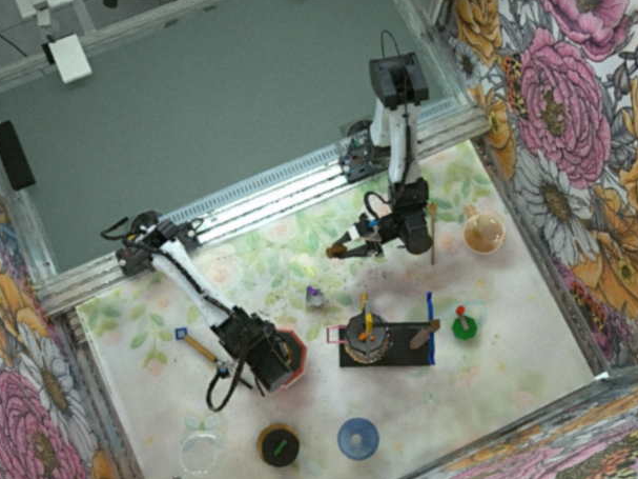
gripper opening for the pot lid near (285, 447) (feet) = 0.3
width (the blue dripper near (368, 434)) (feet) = 0.3
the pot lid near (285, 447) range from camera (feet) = 4.9
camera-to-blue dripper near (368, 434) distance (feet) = 4.9
